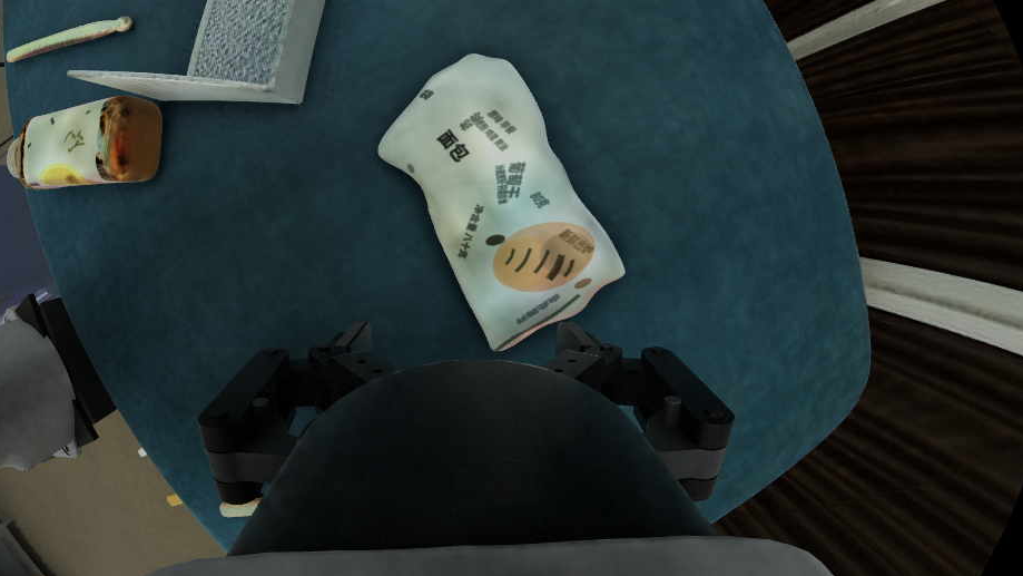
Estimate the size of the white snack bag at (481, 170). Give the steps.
Real span ≈ 17.1 cm
Opposite edges: (429, 79), (567, 318)
Span in the image = √((567 − 429)² + (318 − 79)²) = 276 px
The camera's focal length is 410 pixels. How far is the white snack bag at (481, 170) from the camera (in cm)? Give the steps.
Depth = focal length × real span / span in the image = 410 × 17.1 / 276 = 25.4 cm
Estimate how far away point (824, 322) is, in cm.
27.6
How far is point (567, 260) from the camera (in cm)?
24.2
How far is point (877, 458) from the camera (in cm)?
29.1
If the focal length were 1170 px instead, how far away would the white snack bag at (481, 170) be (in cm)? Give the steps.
Depth = focal length × real span / span in the image = 1170 × 17.1 / 276 = 72.5 cm
